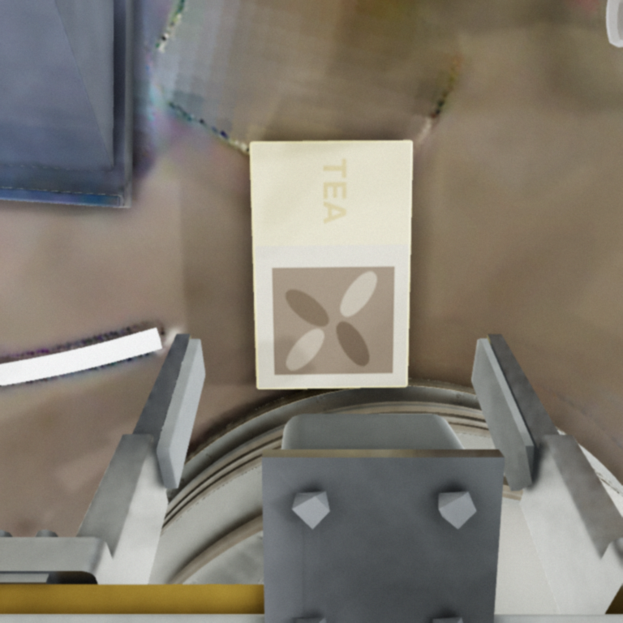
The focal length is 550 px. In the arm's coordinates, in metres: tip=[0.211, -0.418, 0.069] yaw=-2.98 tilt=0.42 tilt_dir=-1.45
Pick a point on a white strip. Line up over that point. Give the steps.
White strip: pixel (7, 372)
Going straight down, the gripper lands at: (331, 328)
Offset right in the picture ≈ -0.131 m
Offset up in the picture ≈ -0.021 m
Picture right, in the arm's axes = (cos(yaw), sin(yaw)) = (cos(-2.98), sin(-2.98)) = (-0.987, -0.161)
Picture up, in the arm's axes = (-sin(yaw), cos(yaw)) = (0.161, -0.987)
Move = offset right × picture right + offset up × picture up = -0.131 × (-0.987, -0.161) + (-0.021) × (0.161, -0.987) = (0.126, 0.042) m
Target = tip + move = (0.211, -0.418) + (0.126, 0.042) = (0.337, -0.376) m
Length of the move = √(0.126² + 0.042²) = 0.133 m
Lined up already (within 0.02 m)? 0.133 ≥ 0.02, so no
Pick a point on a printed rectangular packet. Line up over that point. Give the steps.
Printed rectangular packet: pixel (303, 337)
Going straight down, the gripper lands at: (331, 328)
Offset right in the picture ≈ -0.011 m
Offset up in the picture ≈ -0.003 m
Picture right, in the arm's axes = (cos(yaw), sin(yaw)) = (cos(-2.98), sin(-2.98)) = (-0.987, -0.161)
Picture up, in the arm's axes = (-sin(yaw), cos(yaw)) = (0.161, -0.987)
Move = offset right × picture right + offset up × picture up = -0.011 × (-0.987, -0.161) + (-0.003) × (0.161, -0.987) = (0.010, 0.005) m
Target = tip + move = (0.211, -0.418) + (0.010, 0.005) = (0.221, -0.413) m
Length of the move = √(0.010² + 0.005²) = 0.011 m
Lined up already (within 0.02 m)? 0.011 < 0.02, so yes
